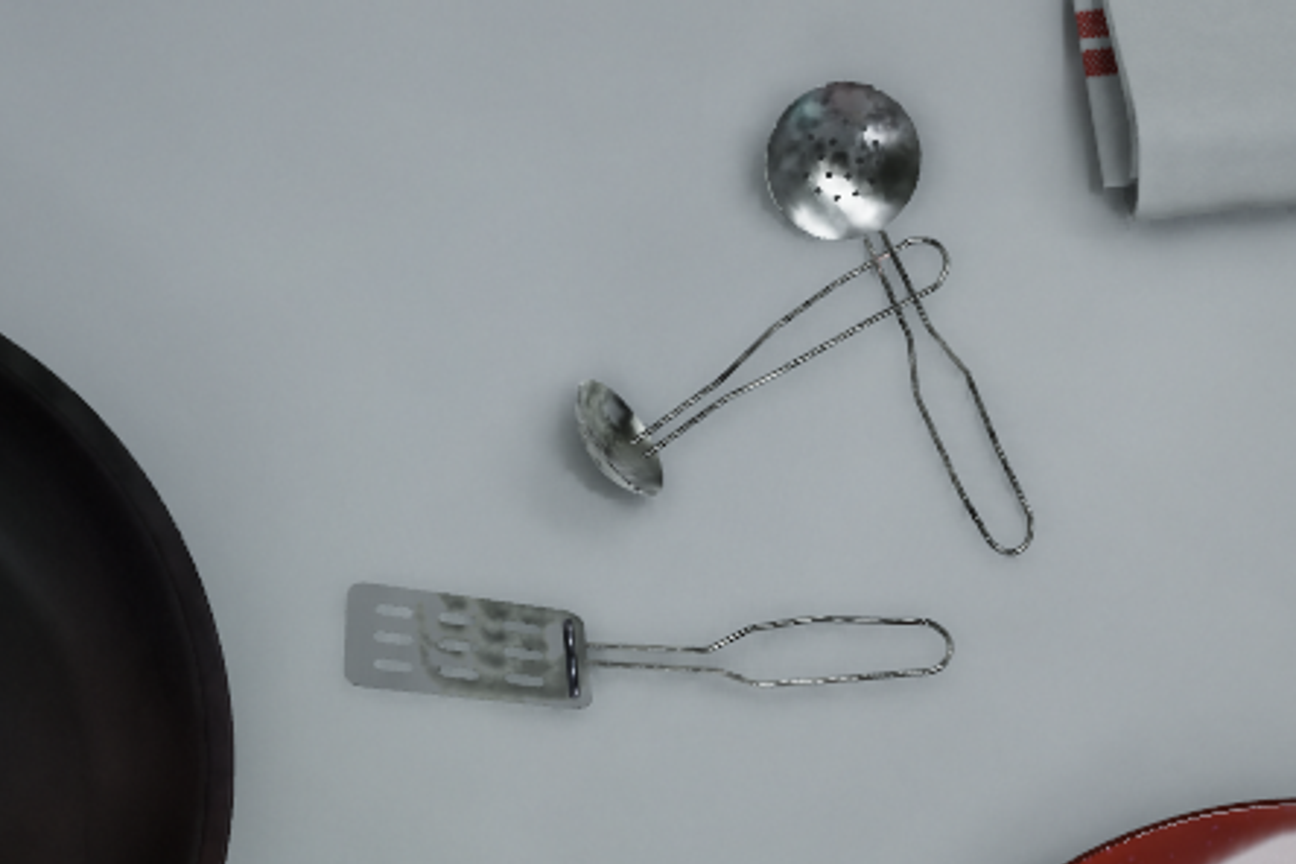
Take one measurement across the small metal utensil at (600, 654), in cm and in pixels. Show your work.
Actual span: about 16.4 cm
Opposite edges: (344, 637), (916, 675)
Span in the image = sqrt((916 - 344)^2 + (675 - 637)^2) = 573 px
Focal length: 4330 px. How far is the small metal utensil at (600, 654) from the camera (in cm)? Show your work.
Depth = focal length * actual span / span in the image = 4330 * 16.4 / 573 = 123.9 cm
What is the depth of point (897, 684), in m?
1.232
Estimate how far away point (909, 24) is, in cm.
129.2
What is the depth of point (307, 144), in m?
1.287
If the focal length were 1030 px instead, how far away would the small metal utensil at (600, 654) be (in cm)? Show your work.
Depth = focal length * actual span / span in the image = 1030 * 16.4 / 573 = 29.5 cm
